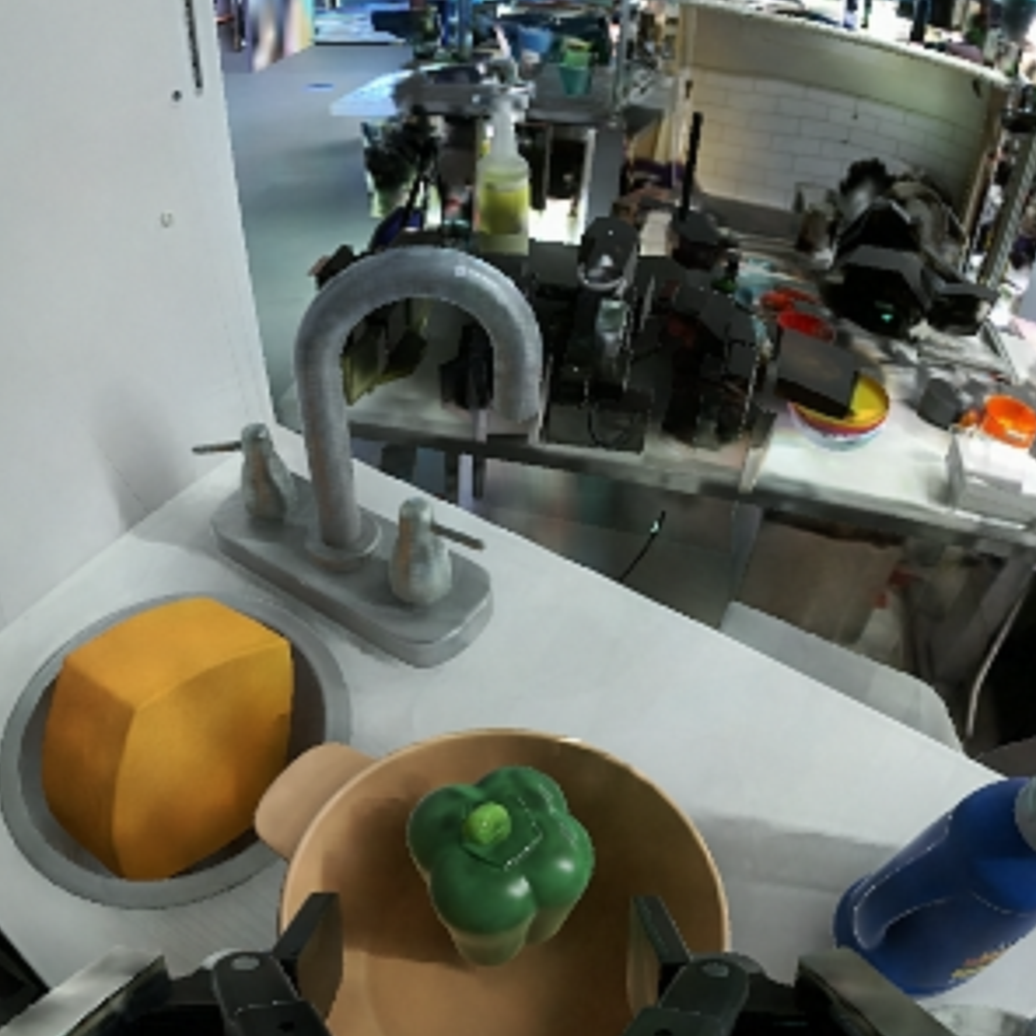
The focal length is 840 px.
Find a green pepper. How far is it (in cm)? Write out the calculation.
Location: (519, 834)
Edge pixels: (430, 896), (578, 822)
Span in the image = √((578 - 430)² + (896 - 822)²) = 165 px
True span ≈ 4.3 cm
Distance from the camera = focal length × true span / span in the image = 840 × 4.3 / 165 = 21.9 cm
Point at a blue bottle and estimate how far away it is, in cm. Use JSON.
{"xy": [911, 925], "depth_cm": 22.5}
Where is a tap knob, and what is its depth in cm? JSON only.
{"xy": [425, 579], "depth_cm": 35.4}
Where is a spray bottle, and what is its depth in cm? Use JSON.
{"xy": [505, 176], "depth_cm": 118.7}
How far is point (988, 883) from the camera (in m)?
0.193
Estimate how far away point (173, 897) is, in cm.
28.5
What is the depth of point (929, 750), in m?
0.332
